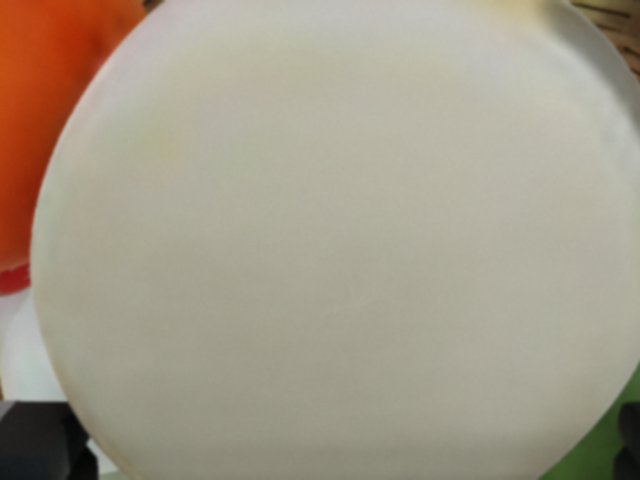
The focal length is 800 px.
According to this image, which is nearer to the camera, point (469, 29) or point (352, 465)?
point (469, 29)

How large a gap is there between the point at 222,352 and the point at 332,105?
3.4 centimetres

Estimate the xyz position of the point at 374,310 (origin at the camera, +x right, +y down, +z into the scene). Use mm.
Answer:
(7, 9, 97)

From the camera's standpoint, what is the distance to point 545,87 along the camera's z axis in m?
0.085

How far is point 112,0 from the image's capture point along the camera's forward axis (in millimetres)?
116

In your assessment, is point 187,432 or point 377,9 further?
point 187,432

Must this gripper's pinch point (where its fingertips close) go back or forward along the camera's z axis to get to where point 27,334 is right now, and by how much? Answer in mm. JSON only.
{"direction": "forward", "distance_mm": 22}

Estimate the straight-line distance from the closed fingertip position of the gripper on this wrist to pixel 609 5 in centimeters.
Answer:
11.5

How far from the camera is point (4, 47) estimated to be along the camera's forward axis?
99 mm

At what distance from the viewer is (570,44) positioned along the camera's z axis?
3.29 inches

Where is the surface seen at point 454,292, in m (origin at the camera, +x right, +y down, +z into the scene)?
(0.016, 0.006, 0.096)

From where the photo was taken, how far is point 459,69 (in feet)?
0.277

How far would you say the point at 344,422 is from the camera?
4.09 inches

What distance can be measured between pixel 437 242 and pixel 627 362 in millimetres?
30

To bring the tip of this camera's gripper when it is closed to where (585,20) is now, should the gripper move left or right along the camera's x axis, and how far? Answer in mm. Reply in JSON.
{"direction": "right", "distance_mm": 23}

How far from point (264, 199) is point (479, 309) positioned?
29 mm

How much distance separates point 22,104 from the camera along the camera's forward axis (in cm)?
10.2

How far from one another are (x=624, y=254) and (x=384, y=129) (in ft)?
0.106

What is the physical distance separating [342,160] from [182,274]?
23 millimetres

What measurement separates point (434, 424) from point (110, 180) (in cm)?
5.0

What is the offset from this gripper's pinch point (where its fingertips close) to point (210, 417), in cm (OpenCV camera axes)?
(-1.9, -0.7, -1.6)

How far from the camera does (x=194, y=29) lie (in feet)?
0.276

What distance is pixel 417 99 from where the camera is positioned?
0.086 m

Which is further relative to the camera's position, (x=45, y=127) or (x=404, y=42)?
(x=45, y=127)

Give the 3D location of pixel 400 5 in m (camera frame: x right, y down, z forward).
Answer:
(0.008, -0.024, 0.082)
